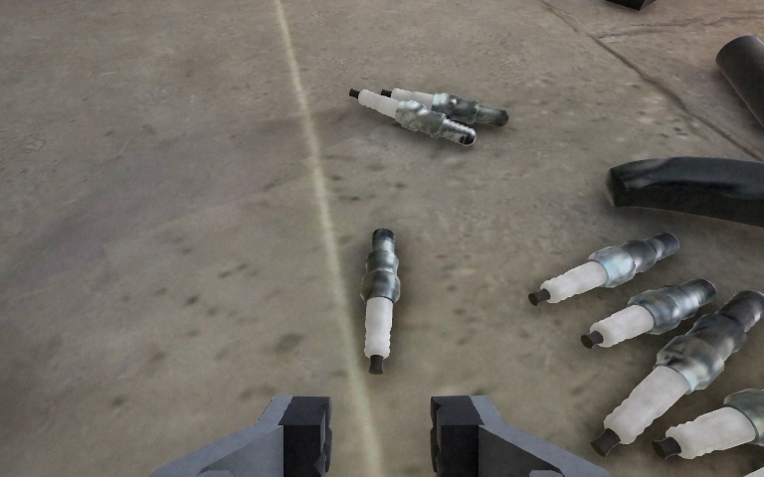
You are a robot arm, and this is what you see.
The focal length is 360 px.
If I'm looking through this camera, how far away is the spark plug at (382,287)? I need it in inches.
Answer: The depth is 5.9 inches.
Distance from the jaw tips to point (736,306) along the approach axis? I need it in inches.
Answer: 1.9 inches more.
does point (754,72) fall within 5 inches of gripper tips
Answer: No
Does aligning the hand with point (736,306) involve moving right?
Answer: Yes
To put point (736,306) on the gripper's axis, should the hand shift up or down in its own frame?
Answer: Move the gripper up.
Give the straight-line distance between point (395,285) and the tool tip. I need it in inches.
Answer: The fingertips are 2.5 inches from point (395,285).
